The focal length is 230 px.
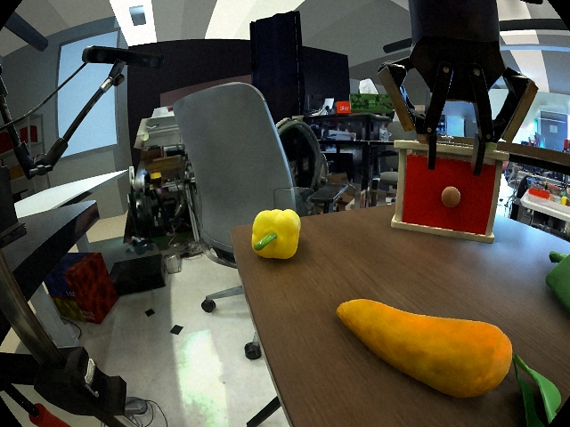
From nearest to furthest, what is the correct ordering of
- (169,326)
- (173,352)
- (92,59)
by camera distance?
(92,59) < (173,352) < (169,326)

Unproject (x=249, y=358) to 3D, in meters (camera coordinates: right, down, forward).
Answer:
(-0.142, 0.590, 0.811)

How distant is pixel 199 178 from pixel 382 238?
0.754 m

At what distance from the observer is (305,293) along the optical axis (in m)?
0.168

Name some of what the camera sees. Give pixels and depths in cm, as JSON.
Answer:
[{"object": "drawer", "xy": [441, 205], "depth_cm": 23.9}, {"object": "orange carrot", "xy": [460, 349], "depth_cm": 6.7}, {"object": "wooden box", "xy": [500, 157], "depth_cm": 17.6}, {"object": "yellow bell pepper", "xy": [272, 224], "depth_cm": 20.8}, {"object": "grey chair", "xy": [240, 131], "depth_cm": 60.9}]

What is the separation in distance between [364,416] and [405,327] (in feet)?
0.154

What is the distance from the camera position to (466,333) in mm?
71

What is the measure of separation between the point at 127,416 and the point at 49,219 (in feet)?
2.896

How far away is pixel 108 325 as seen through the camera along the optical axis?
3.001ft

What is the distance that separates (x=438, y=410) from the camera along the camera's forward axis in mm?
63

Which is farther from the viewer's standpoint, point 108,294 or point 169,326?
point 108,294

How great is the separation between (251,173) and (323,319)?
1.913 feet

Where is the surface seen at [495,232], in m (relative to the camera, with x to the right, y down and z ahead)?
(0.301, 0.027, 0.236)

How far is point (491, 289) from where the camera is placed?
0.135 m

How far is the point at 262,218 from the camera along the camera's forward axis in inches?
8.30

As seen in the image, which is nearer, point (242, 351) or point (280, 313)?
point (280, 313)

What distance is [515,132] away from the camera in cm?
11.4

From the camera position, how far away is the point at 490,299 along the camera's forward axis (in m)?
0.125
